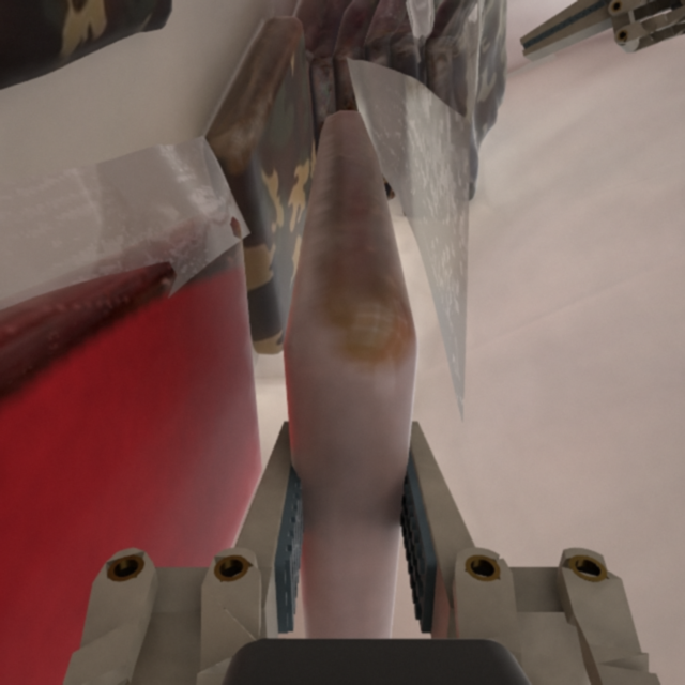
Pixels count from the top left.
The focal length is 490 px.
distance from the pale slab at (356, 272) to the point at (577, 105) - 73.5 cm
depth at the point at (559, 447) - 33.9 cm
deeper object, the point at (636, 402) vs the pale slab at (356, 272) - the point at (636, 402)
